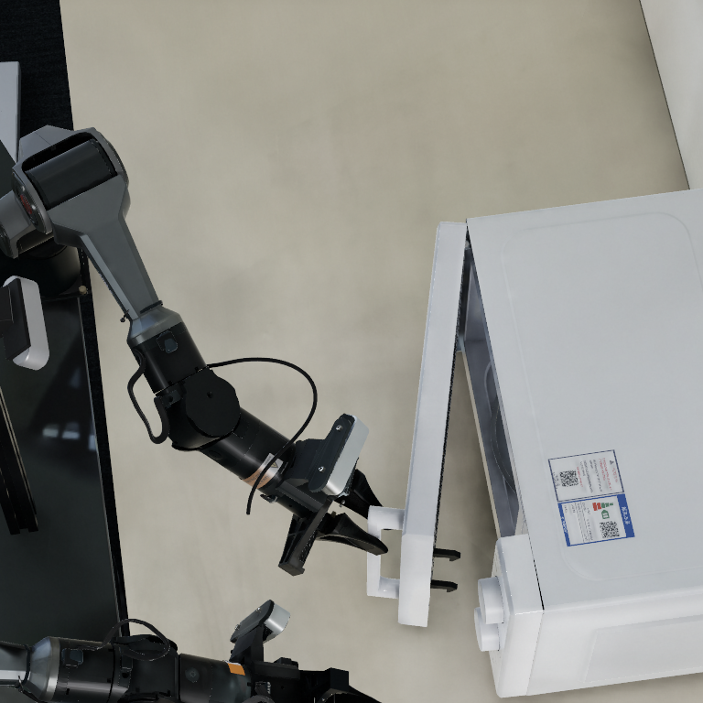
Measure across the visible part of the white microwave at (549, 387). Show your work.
Real span: about 48.9 cm
Edge pixels: (549, 208), (549, 692)
Span in the image = 692 - 208 = 484 px
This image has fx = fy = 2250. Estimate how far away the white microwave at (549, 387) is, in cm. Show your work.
Depth = focal length * real span / span in the image = 2250 * 48.9 / 484 = 227.3 cm
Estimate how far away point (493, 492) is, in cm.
237.1
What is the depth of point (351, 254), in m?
2.575
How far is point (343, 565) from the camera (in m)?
2.395
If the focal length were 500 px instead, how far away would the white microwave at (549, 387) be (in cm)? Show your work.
Depth = focal length * real span / span in the image = 500 * 48.9 / 484 = 50.5 cm
